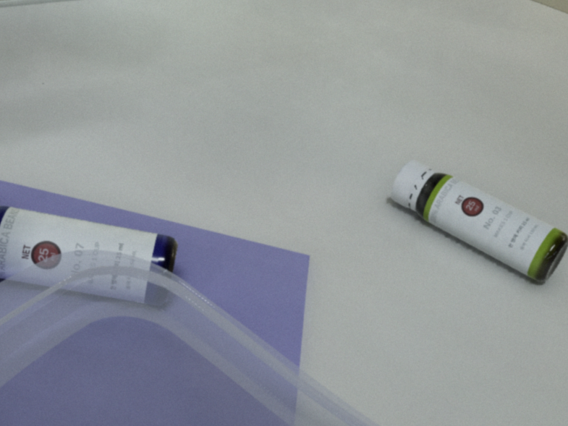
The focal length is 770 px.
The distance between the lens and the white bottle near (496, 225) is 13 inches.
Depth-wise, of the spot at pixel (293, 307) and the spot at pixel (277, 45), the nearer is the spot at pixel (293, 307).
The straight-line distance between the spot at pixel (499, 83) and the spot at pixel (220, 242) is 13 inches.
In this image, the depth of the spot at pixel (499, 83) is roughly 22 inches.
